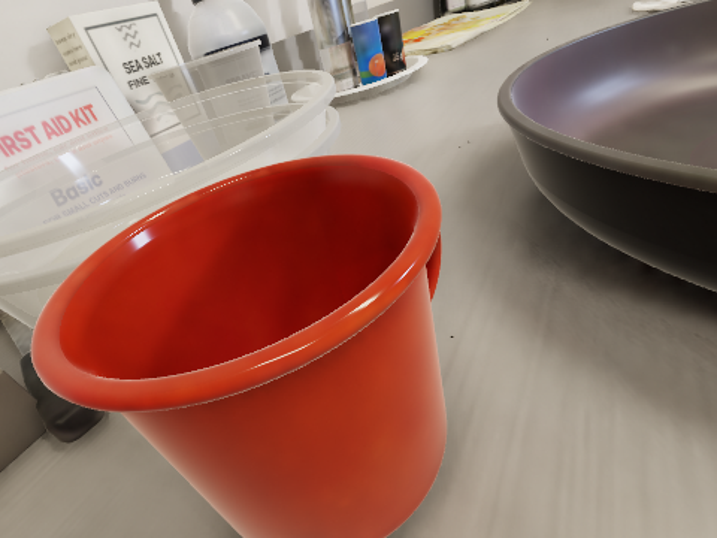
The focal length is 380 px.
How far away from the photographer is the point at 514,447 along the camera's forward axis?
0.377 ft

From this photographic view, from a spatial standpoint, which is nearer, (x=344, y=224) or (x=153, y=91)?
(x=344, y=224)

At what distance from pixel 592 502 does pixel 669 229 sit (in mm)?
84

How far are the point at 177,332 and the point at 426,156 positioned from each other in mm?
259

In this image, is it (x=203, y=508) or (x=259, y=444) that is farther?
(x=203, y=508)

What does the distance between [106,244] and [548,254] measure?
17.8cm

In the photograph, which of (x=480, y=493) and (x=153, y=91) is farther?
(x=153, y=91)

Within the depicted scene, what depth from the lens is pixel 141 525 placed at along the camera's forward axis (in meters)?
0.12

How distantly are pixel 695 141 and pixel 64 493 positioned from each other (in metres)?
0.35

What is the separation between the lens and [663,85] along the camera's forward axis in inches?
11.17

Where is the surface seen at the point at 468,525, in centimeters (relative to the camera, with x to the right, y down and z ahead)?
(2.8, 6.7, 10.1)

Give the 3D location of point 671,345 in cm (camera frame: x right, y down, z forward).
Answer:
(10.3, 2.5, 13.2)

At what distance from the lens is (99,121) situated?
0.33 metres

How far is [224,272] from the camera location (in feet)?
0.42

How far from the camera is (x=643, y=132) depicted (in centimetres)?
25.5

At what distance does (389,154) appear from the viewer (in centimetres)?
34.3

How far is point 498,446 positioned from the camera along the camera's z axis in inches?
4.57
